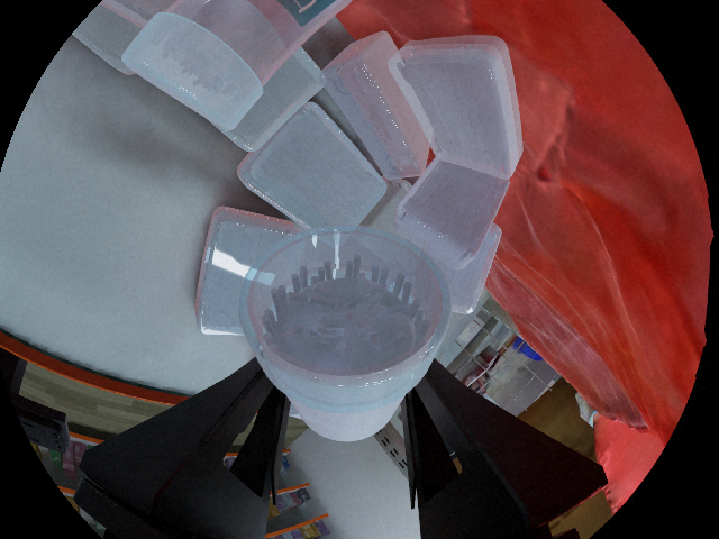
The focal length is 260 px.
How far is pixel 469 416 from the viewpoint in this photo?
1.86 inches

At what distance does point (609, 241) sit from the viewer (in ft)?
0.294

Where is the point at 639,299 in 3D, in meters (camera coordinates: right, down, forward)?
(0.147, 0.016, 0.075)

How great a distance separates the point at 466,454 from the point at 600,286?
162mm

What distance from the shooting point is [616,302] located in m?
0.103

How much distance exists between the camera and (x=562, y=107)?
70mm

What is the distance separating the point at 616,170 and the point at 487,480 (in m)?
0.122

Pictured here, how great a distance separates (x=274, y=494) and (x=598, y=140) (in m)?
0.184

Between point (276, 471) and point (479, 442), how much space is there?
68mm

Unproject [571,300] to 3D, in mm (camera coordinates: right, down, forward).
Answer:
(180, 26, 165)

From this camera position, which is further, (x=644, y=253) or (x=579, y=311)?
(x=579, y=311)

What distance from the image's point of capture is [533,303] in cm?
27.9

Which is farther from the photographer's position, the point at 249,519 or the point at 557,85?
the point at 557,85

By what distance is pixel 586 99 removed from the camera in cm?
5.6

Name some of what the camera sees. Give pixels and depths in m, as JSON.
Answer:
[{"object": "plastic container", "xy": [306, 308], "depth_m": 0.054}, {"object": "box", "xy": [446, 90], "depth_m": 0.094}]

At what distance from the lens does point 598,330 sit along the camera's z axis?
14.2 cm

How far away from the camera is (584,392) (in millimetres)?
263

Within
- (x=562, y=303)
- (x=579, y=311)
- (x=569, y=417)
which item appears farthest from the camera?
(x=569, y=417)
